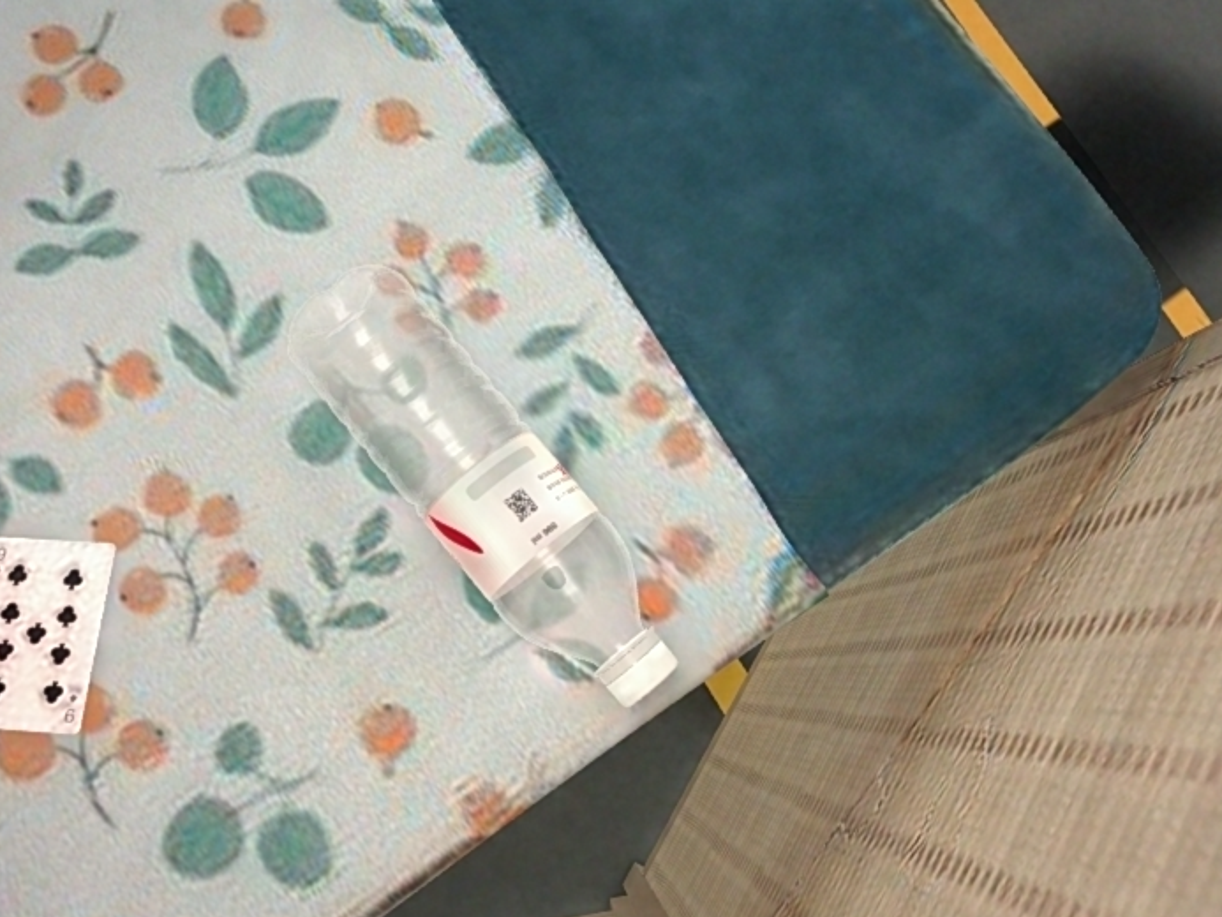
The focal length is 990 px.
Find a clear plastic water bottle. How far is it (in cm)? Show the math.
Location: (522, 499)
Edge pixels: (326, 290), (633, 664)
Size in pixels = √((633 − 326)² + (664 − 290)²) = 484 px
Physical size ≈ 20.6 cm
Distance = focal length × physical size / size in pixels = 990 × 20.6 / 484 = 42.1 cm
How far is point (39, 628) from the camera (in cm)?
44.7
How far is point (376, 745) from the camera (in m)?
0.449
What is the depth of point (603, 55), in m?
0.524
